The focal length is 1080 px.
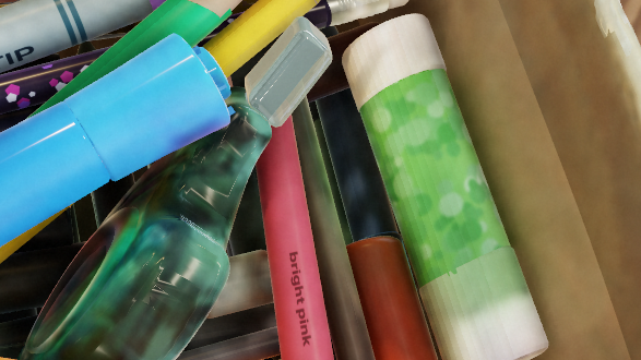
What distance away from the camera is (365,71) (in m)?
0.215

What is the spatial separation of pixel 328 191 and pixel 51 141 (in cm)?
6.0

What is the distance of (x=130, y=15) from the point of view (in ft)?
0.668

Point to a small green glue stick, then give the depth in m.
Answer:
[458,191], 0.205 m

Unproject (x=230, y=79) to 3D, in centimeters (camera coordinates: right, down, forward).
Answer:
(-1.7, -1.9, 20.0)

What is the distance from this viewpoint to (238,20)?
19.3 cm

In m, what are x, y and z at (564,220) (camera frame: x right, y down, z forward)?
(0.042, 0.007, 0.191)

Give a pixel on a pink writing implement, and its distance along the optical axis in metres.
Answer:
[308, 313], 0.193 metres

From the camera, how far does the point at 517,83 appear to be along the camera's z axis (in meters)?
0.196

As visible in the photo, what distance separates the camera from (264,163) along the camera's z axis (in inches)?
7.93

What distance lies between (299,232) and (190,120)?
0.117 ft

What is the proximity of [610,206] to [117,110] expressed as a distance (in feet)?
0.260

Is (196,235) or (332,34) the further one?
(332,34)

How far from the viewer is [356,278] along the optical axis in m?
0.205

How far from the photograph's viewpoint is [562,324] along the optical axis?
0.199 meters

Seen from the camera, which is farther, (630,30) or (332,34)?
(332,34)

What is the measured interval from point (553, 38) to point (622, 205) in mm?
30

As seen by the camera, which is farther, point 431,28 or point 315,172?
point 431,28

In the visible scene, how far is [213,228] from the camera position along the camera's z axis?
18.5 cm
